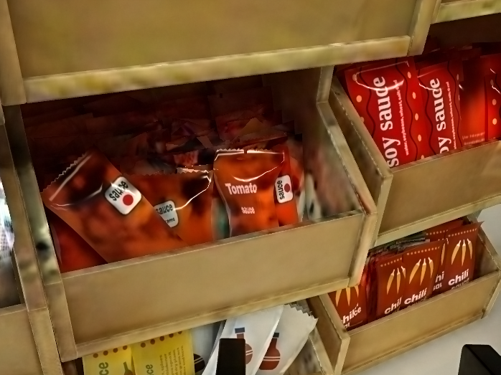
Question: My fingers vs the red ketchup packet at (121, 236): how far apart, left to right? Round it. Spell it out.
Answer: Eight centimetres left

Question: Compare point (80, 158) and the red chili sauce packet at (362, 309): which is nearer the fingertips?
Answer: Point (80, 158)

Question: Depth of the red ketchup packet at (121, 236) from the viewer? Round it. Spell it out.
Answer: Twenty-seven centimetres

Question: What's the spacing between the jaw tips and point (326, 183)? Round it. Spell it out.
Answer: Sixteen centimetres

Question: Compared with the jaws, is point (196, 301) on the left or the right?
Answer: Left

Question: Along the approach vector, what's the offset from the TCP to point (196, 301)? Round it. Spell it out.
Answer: Eleven centimetres

